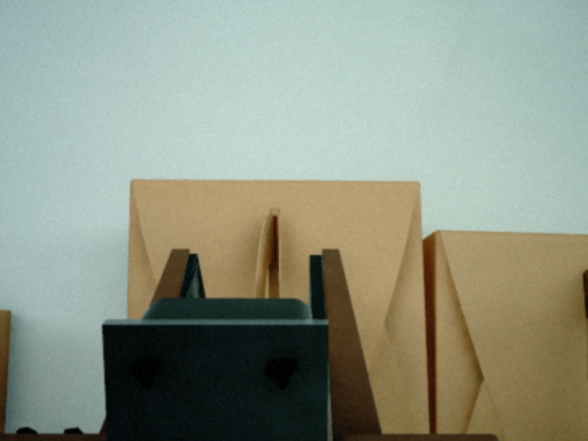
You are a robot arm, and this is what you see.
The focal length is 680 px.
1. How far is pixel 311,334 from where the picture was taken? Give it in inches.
Approximately 3.2 inches.
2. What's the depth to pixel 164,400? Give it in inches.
Approximately 3.3 inches.
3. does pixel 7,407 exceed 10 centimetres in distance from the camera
Yes.
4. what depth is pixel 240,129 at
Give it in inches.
Approximately 12.3 inches.
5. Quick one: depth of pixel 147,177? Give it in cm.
Approximately 31.0 centimetres.
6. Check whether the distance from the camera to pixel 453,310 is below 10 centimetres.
No.
